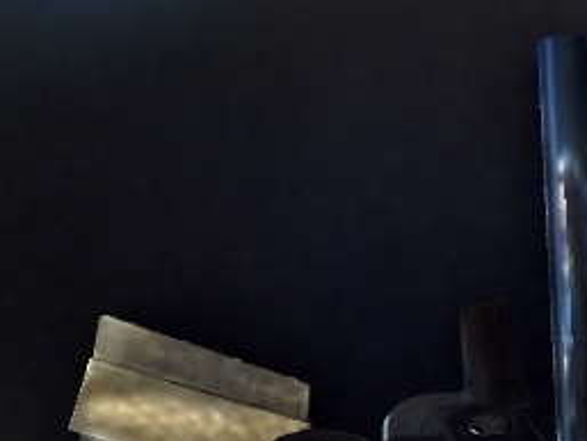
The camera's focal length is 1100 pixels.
Given the spot at [416, 426] and the spot at [528, 250], return the one closer to the camera. -> The spot at [416, 426], it seems.
How far does the spot at [268, 417] lie from the point of view of this shot? -> I'd estimate 17.6 cm.
From the spot at [1, 389], how far is the spot at [521, 202]? -> Straight line: 9.4 cm.
